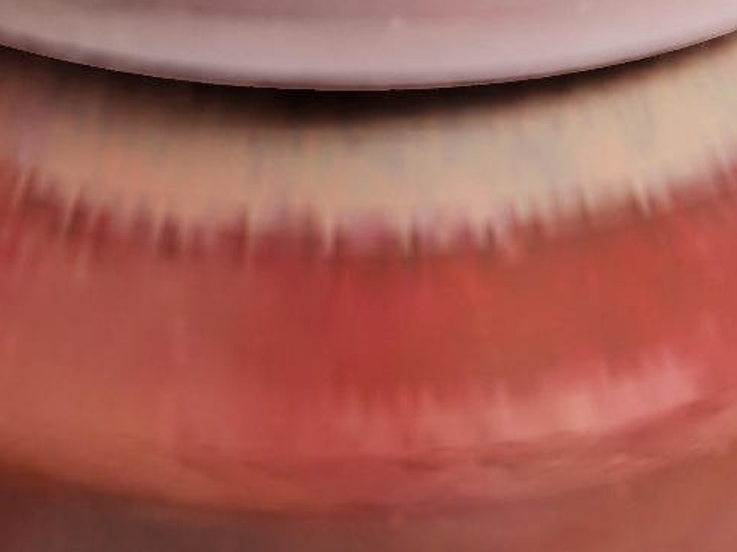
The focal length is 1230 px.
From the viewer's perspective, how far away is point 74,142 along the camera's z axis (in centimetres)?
4.1

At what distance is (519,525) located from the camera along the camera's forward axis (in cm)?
4.3

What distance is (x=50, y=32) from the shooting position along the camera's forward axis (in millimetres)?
38

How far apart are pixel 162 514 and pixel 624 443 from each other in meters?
0.02

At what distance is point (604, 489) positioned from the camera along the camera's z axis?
4.3 centimetres

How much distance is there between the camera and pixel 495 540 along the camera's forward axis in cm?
4.3

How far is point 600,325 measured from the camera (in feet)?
0.14

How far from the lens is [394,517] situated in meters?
0.04

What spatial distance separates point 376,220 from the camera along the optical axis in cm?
4.1

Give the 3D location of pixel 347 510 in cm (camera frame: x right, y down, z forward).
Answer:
(-0.1, 0.8, 4.1)

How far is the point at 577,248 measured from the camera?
42 millimetres

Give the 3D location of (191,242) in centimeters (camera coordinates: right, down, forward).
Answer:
(-0.6, -0.1, 4.0)

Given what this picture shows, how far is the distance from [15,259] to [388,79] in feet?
0.05

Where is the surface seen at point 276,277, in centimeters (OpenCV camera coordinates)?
(-0.3, 0.0, 4.0)
